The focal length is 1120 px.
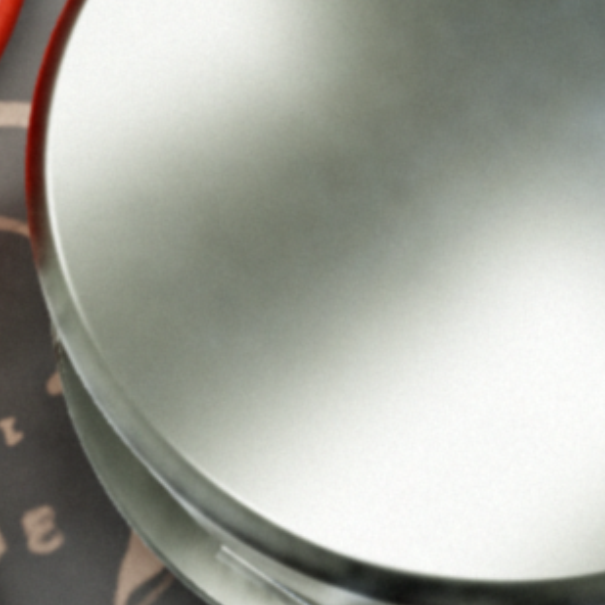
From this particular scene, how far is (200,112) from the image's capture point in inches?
4.13

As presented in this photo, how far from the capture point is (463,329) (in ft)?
0.32

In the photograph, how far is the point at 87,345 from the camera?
0.322 ft

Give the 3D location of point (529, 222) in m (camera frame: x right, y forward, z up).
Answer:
(0.020, 0.100, 0.007)

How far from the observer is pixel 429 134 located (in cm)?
10.3

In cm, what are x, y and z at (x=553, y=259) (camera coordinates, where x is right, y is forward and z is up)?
(2.2, 9.8, 0.4)

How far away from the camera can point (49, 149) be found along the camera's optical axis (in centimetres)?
10.4

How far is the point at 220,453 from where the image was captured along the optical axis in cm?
9.4

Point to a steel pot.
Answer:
(390, 382)

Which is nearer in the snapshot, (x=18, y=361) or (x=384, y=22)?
(x=384, y=22)

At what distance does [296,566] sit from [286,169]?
0.04m

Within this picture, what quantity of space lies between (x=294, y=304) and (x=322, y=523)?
19mm

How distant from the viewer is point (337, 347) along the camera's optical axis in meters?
0.10

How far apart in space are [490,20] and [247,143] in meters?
0.03

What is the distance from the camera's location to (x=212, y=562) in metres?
0.12

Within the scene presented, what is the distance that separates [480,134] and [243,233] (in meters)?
0.02

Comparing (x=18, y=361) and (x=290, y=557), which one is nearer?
(x=290, y=557)
